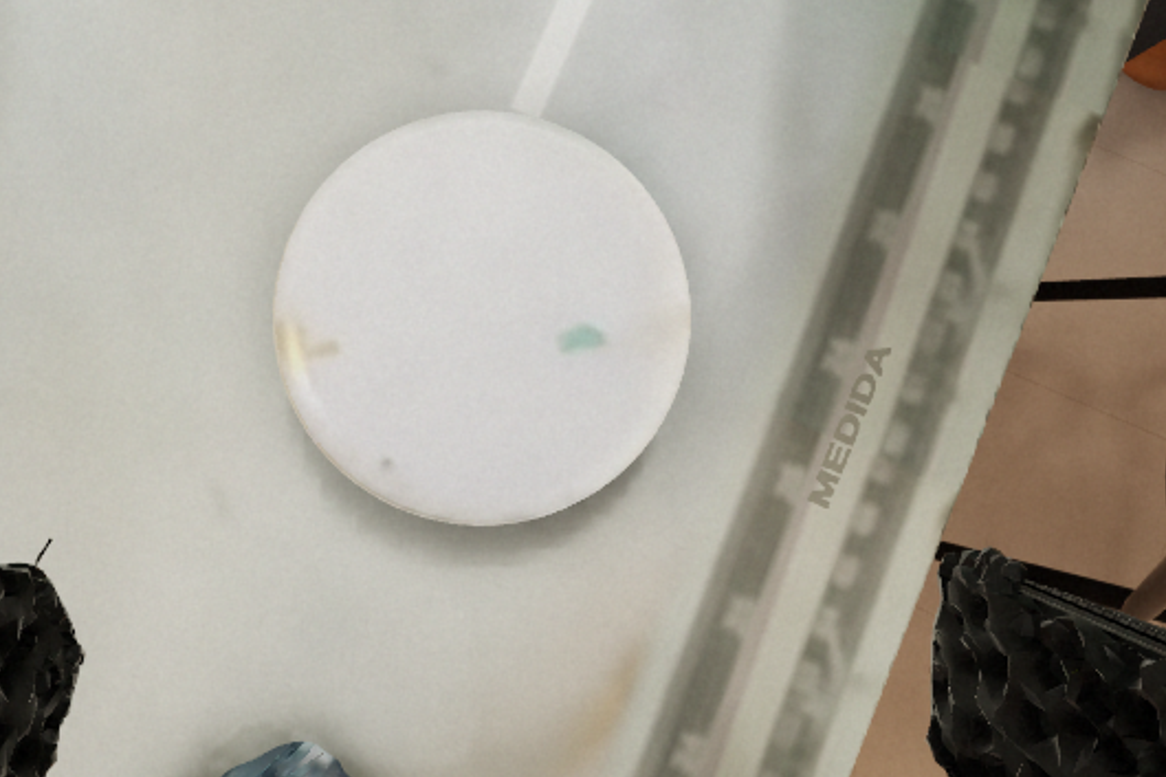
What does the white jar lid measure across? 3in
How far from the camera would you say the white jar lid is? 5in
